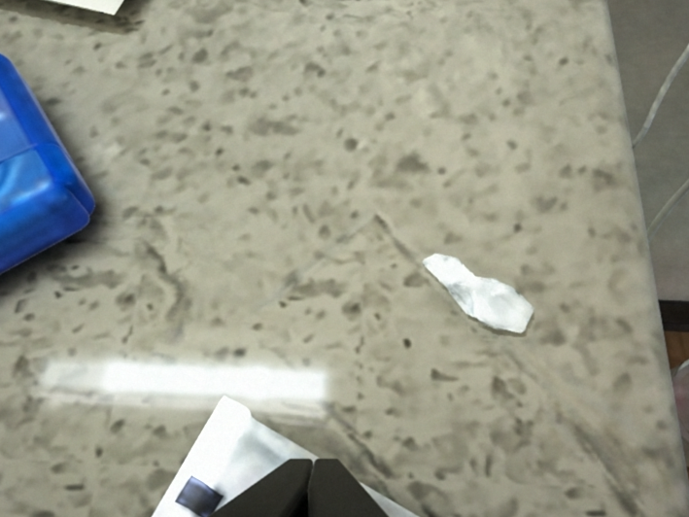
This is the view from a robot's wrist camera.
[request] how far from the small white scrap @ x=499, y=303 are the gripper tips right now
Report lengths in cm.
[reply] The fingertips are 5.5 cm from the small white scrap @ x=499, y=303.
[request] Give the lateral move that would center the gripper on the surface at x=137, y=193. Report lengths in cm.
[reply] My estimate is 4.6 cm to the left.
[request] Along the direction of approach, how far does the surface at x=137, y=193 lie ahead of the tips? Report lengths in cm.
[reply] About 5.0 cm along the axis.
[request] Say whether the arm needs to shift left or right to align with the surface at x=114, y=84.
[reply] Left.
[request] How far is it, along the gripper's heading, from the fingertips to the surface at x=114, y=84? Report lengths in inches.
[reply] 2.7 in.
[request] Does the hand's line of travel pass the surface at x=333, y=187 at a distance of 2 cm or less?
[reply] no
